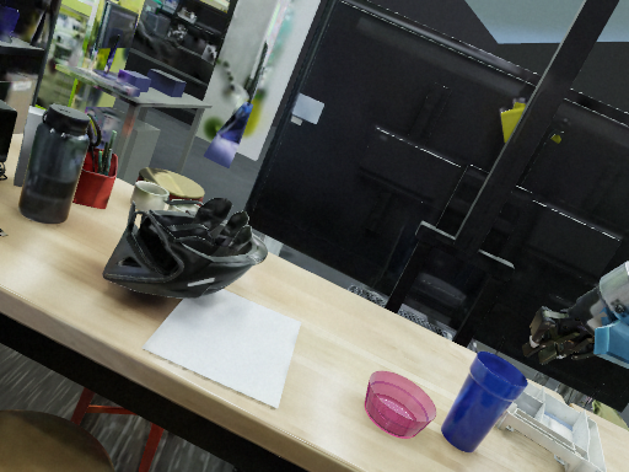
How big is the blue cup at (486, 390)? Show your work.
Actual span: about 16.7 cm
Opposite edges: (449, 443), (508, 361)
Span in pixels = sqrt((508 - 449)^2 + (443 - 361)^2) = 101 px
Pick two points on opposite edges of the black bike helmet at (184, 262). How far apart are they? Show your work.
Actual span: about 17.2 cm
Opposite edges: (182, 200), (186, 298)
Span in pixels = sqrt((186 - 182)^2 + (298 - 200)^2) = 98 px
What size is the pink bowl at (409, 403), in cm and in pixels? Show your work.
Actual span: about 11.6 cm
Opposite edges: (369, 377), (422, 430)
Span in pixels = sqrt((422 - 369)^2 + (430 - 377)^2) = 75 px
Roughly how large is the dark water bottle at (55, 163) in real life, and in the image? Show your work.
Actual span: about 21.7 cm
Opposite edges: (38, 222), (71, 108)
Span in pixels = sqrt((71 - 38)^2 + (222 - 108)^2) = 119 px
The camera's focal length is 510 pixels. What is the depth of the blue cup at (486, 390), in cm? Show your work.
Distance from the camera = focal length * actual span / span in pixels = 510 * 16.7 / 101 = 84.3 cm
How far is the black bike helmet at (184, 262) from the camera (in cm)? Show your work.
Distance from the camera = focal length * actual span / span in pixels = 510 * 17.2 / 98 = 89.5 cm
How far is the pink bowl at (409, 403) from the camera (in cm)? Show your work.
Distance from the camera = focal length * actual span / span in pixels = 510 * 11.6 / 75 = 78.9 cm
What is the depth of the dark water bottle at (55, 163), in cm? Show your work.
Distance from the camera = focal length * actual span / span in pixels = 510 * 21.7 / 119 = 93.0 cm
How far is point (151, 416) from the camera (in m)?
0.748
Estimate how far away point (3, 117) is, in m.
1.059
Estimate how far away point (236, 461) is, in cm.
73.7
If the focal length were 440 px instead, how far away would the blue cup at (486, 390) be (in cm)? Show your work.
Distance from the camera = focal length * actual span / span in pixels = 440 * 16.7 / 101 = 72.8 cm
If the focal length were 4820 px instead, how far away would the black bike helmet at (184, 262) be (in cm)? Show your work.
Distance from the camera = focal length * actual span / span in pixels = 4820 * 17.2 / 98 = 846.0 cm
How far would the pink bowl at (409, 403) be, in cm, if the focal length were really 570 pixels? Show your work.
Distance from the camera = focal length * actual span / span in pixels = 570 * 11.6 / 75 = 88.2 cm
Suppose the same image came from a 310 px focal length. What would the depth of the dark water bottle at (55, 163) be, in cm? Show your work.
Distance from the camera = focal length * actual span / span in pixels = 310 * 21.7 / 119 = 56.5 cm
